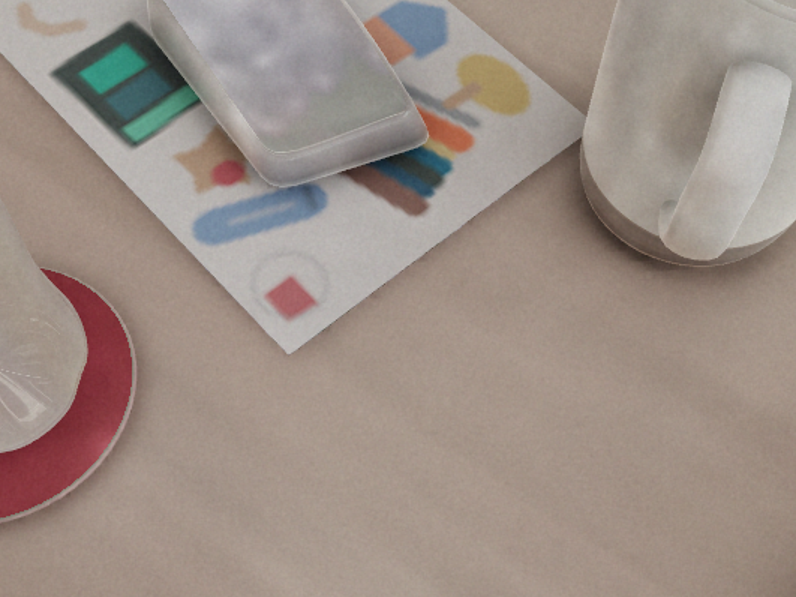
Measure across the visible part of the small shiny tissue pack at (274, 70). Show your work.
Physical size ≈ 6.3 cm
Opposite edges: (214, 116), (353, 11)
Size in the image = sqrt((353 - 214)^2 + (116 - 11)^2) = 174 px
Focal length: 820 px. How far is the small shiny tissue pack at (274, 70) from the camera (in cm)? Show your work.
Distance = focal length * physical size / size in the image = 820 * 6.3 / 174 = 29.7 cm
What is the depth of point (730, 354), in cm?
27.6
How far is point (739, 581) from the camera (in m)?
0.247
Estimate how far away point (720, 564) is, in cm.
24.9
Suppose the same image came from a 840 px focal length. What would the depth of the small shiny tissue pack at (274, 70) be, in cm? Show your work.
Distance = focal length * physical size / size in the image = 840 * 6.3 / 174 = 30.4 cm
